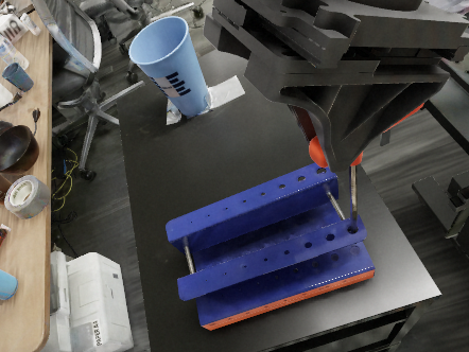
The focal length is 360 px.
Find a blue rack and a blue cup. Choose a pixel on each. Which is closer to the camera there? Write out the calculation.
Blue rack: at (260, 257), depth ~ 34.9 cm
Blue cup: at (157, 56), depth ~ 55.0 cm
Depths: 34.9 < 55.0
Closer: blue rack
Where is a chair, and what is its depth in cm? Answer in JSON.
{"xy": [70, 52], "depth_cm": 145.0}
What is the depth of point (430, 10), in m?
0.15
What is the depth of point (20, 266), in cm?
92.1
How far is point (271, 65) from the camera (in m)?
0.13
